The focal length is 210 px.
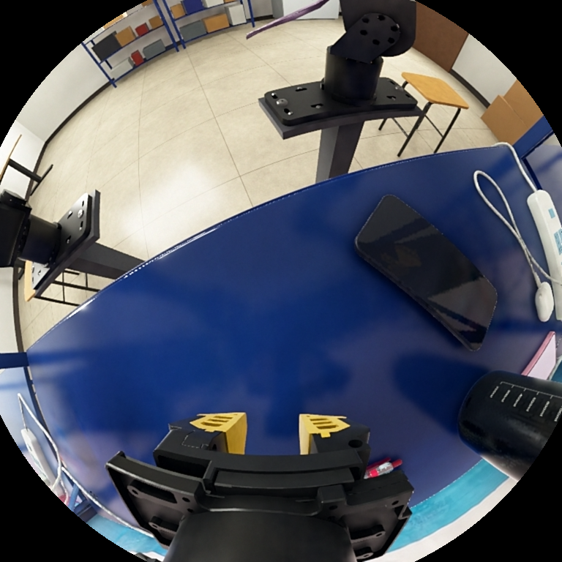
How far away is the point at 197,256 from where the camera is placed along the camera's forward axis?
0.18m

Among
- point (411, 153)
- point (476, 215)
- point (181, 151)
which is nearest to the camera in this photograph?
point (476, 215)

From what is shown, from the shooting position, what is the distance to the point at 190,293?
0.581ft

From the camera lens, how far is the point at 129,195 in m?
1.04

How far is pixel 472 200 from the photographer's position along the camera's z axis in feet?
0.56

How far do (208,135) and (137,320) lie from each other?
52.05 inches

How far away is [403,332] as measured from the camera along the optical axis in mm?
159

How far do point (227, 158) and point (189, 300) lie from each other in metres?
1.10

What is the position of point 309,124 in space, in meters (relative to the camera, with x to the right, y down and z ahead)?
(0.030, -0.167, 0.184)

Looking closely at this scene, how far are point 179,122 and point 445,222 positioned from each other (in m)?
1.67

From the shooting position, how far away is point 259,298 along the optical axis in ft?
0.56

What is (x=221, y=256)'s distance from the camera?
18.0 centimetres

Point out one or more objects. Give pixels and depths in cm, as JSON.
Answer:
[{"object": "black phone", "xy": [432, 271], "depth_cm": 15.1}, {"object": "stool", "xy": [91, 289], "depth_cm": 84.0}, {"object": "white cable", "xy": [519, 238], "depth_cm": 15.4}]

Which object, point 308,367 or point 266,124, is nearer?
point 308,367

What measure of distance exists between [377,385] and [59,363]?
0.42 meters

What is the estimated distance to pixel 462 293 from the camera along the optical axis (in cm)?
14.4

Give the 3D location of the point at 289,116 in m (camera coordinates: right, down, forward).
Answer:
(0.009, -0.169, 0.176)

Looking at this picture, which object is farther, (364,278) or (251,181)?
(251,181)
